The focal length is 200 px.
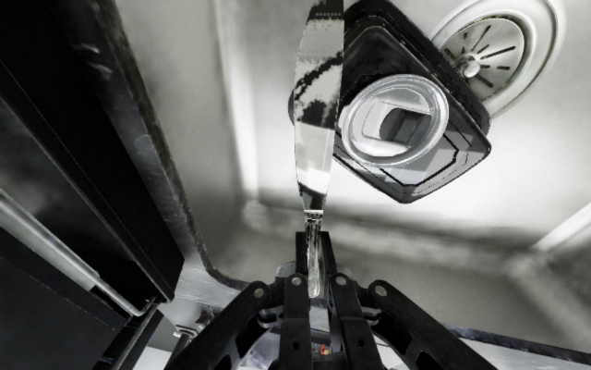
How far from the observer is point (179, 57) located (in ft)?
0.538

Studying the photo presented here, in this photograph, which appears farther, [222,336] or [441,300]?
[441,300]

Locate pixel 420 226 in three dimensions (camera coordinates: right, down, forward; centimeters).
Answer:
(21.5, 7.1, 33.9)

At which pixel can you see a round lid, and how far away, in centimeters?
[397, 114], 18.1 centimeters

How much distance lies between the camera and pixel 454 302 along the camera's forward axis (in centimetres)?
29.1

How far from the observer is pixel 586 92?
0.196 m

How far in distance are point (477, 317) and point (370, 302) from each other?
308mm

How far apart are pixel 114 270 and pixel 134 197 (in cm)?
15.1

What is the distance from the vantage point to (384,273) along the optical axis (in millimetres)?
321

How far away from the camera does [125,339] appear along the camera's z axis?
0.622 ft

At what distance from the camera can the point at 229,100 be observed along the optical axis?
24.7 centimetres

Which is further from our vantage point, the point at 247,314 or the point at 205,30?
the point at 205,30

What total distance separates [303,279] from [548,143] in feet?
1.086

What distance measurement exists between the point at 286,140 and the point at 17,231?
9.39 inches

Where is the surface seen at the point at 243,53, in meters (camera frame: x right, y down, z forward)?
(-0.059, -0.149, 0.223)

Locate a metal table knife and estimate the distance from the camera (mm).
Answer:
[313,156], 104 mm

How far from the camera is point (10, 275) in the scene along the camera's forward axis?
3.83 inches

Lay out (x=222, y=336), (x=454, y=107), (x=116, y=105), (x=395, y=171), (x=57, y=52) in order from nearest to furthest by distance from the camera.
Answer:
(x=222, y=336), (x=57, y=52), (x=116, y=105), (x=454, y=107), (x=395, y=171)

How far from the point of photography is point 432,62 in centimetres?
19.9
